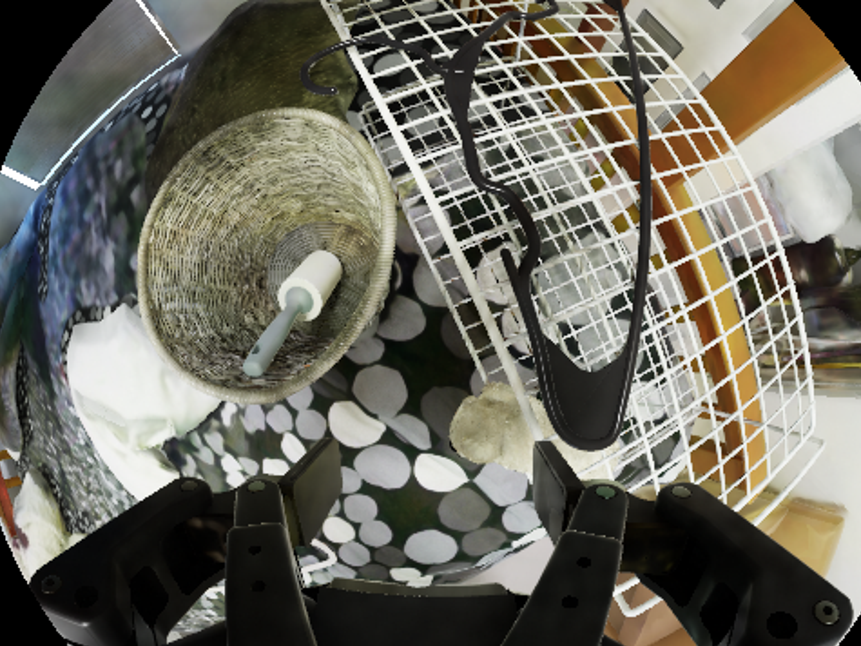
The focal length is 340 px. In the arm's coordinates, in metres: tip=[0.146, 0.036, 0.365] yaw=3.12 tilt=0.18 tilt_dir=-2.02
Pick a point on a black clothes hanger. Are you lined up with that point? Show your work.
Black clothes hanger: at (593, 400)
Spot straight below the gripper: (429, 386)
Gap right in the picture ~ 0.079 m
Gap up in the picture ~ 0.017 m, after correcting for the viewing angle (in raw pixels, the point is below the landing spot)
Picture right, in the arm's axes = (cos(yaw), sin(yaw)) = (cos(3.12), sin(3.12)) = (-1.000, 0.022)
Picture up, in the arm's axes = (-sin(yaw), cos(yaw)) = (-0.022, -1.000)
Move = gap right * picture right + gap up * picture up = 0.079 * (-1.000, 0.022) + 0.017 * (-0.022, -1.000) = (-0.079, -0.015) m
Goal = tip + move = (0.146, 0.036) + (-0.079, -0.015) = (0.067, 0.021) m
Length of the move = sqrt((-0.079)**2 + (-0.015)**2) = 0.080 m
Lined up (within 0.02 m)? 0.080 >= 0.02, so no
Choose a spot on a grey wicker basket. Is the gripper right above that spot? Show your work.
Grey wicker basket: at (330, 169)
Spot straight below the gripper: (429, 386)
Gap right in the picture ~ -0.116 m
Gap up in the picture ~ 0.250 m
Picture right, in the arm's axes = (cos(yaw), sin(yaw)) = (cos(3.12), sin(3.12)) = (-1.000, 0.022)
Picture up, in the arm's axes = (-sin(yaw), cos(yaw)) = (-0.022, -1.000)
Move = gap right * picture right + gap up * picture up = -0.116 * (-1.000, 0.022) + 0.250 * (-0.022, -1.000) = (0.111, -0.253) m
Goal = tip + move = (0.146, 0.036) + (0.111, -0.253) = (0.257, -0.217) m
Length of the move = sqrt(0.111**2 + (-0.253)**2) = 0.276 m
Lined up (within 0.02 m)? 0.276 >= 0.02, so no
